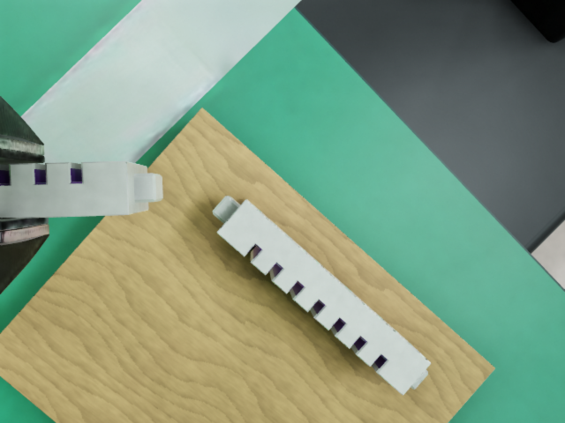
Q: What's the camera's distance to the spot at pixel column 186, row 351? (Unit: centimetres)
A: 21.7 cm.
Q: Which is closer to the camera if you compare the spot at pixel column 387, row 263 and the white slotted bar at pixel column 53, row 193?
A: The white slotted bar at pixel column 53, row 193.
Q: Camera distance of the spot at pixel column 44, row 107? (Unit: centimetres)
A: 25.1 cm.
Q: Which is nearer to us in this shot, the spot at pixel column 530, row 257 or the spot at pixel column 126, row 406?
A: The spot at pixel column 126, row 406.
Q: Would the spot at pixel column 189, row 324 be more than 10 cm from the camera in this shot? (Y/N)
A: Y.
